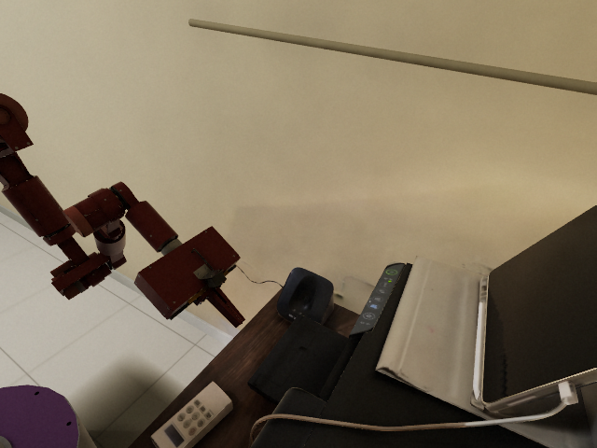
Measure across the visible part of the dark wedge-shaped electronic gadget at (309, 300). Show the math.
Actual size ≈ 11.8 cm
Edges: (282, 288), (332, 311)
Apparent size = √((332 - 282)² + (311 - 288)²) = 55 px
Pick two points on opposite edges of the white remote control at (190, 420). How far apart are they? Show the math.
Actual size ≈ 5.4 cm
Edges: (181, 409), (204, 435)
Apparent size = √((204 - 181)² + (435 - 409)²) = 35 px
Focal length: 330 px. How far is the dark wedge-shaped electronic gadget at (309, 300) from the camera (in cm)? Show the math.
Distance = focal length × actual size / apparent size = 330 × 11.8 / 55 = 70.8 cm
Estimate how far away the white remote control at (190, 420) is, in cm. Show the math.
Distance = focal length × actual size / apparent size = 330 × 5.4 / 35 = 50.9 cm
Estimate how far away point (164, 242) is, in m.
0.583
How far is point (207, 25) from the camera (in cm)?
86.3
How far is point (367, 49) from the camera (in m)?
0.688
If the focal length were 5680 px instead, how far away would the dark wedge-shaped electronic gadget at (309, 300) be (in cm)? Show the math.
Distance = focal length × actual size / apparent size = 5680 × 11.8 / 55 = 1218.6 cm
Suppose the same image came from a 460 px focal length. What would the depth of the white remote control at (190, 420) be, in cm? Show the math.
Distance = focal length × actual size / apparent size = 460 × 5.4 / 35 = 71.0 cm
